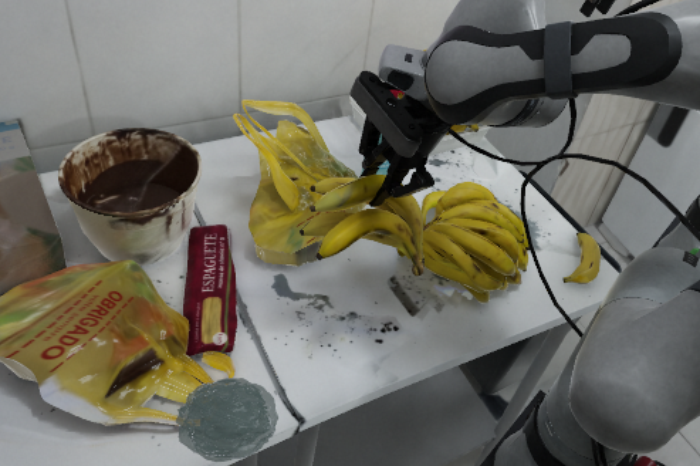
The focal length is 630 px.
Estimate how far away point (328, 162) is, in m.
1.149
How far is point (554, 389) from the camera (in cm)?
74.5
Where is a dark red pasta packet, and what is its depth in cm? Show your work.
Location: (210, 282)
Opposite edges: (184, 290), (236, 290)
Size in the image = 236 - 184 = 52 px
Real size: about 8.2 cm
Depth = focal length * real size / size in the image = 630 * 8.2 / 52 = 99.3 cm
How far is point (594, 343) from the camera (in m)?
0.609
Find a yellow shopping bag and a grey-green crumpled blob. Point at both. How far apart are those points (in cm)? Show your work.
Yellow shopping bag: at (84, 336), depth: about 83.0 cm
Grey-green crumpled blob: at (244, 426), depth: about 83.2 cm
Difference in the image plane: about 24.3 cm
Depth difference = 83.2 - 83.0 = 0.2 cm
Total distance = sqrt(difference in the image plane^2 + depth difference^2) = sqrt(24.3^2 + 0.2^2) = 24.3 cm
